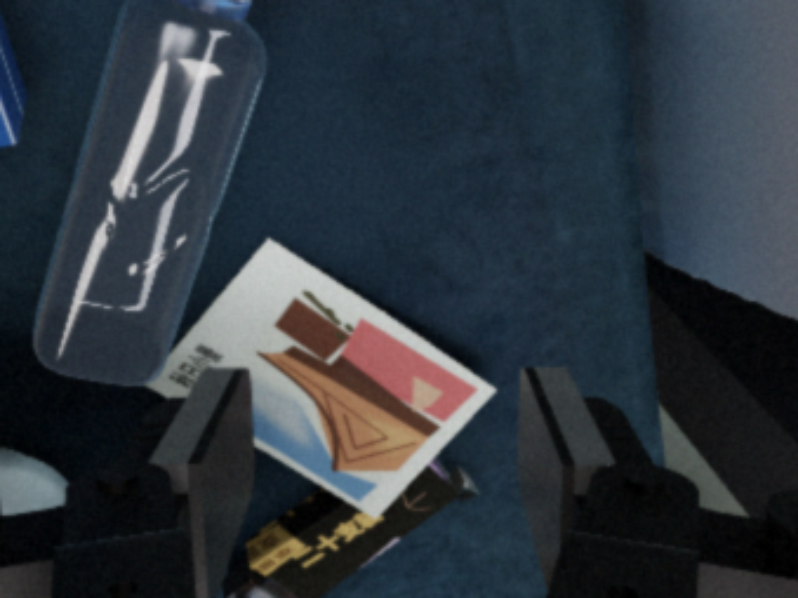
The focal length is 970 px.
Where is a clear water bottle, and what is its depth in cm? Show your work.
Pixel: (180, 34)
Opposite edges: (77, 160), (218, 207)
Size in the image = √((218 - 77)² + (207 - 160)²) = 149 px
Actual size ≈ 5.6 cm
Depth = focal length · actual size / size in the image = 970 · 5.6 / 149 = 36.5 cm
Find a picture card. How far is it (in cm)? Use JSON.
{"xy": [351, 422], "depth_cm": 48.5}
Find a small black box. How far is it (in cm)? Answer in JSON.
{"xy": [309, 556], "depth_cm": 51.4}
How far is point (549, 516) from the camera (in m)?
0.128
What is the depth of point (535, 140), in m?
0.447
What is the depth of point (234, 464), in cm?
14.3
